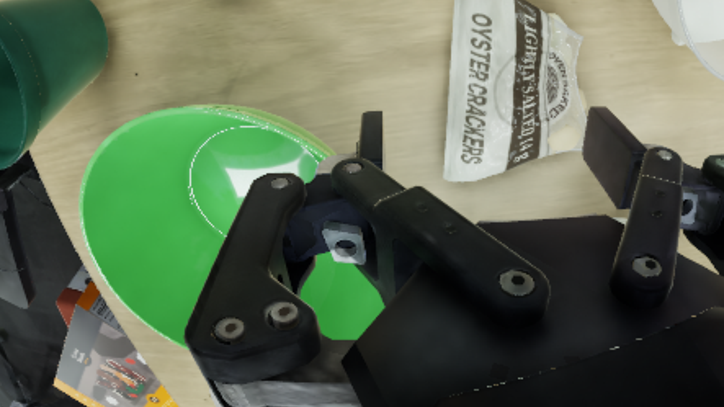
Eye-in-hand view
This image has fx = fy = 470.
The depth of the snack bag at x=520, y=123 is 9 inches.
